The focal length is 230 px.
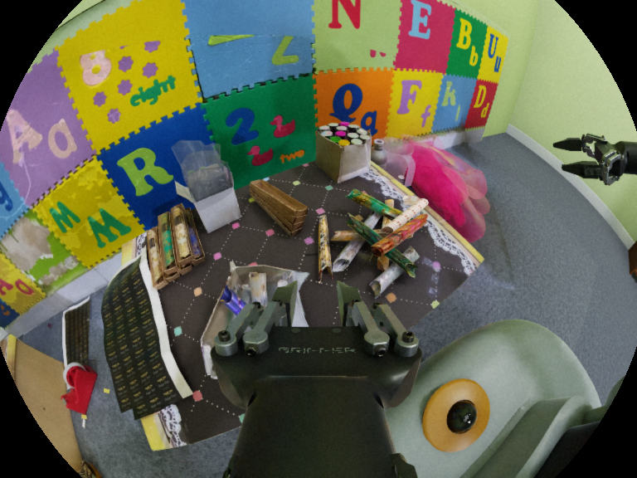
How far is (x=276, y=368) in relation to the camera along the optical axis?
7.9 centimetres

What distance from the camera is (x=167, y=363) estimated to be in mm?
226

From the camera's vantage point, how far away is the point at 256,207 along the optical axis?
1.378 feet

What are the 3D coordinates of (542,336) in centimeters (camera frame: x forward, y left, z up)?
(22.4, -36.0, -15.7)

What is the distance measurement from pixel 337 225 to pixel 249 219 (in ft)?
0.51

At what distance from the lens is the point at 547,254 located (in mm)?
609

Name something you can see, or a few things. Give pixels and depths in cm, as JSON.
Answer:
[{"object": "white roll", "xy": [342, 263], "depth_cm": 33.8}, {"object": "white box", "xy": [211, 216], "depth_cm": 36.3}, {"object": "large black sticker sheets", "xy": [128, 313], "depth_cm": 27.5}, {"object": "sticker sheet", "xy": [77, 313], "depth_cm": 49.9}]

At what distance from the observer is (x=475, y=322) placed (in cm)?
49.7

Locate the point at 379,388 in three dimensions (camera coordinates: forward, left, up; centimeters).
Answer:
(6.7, -2.1, -5.2)

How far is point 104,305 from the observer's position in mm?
279

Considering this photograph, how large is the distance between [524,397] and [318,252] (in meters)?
0.38

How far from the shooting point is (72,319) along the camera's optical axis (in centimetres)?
47.9

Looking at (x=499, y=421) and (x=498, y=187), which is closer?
(x=499, y=421)

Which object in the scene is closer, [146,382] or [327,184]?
[146,382]

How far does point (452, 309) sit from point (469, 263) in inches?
10.58

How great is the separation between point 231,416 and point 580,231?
5.290 ft

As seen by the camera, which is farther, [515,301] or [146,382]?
[515,301]

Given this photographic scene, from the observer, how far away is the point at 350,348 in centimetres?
9.3
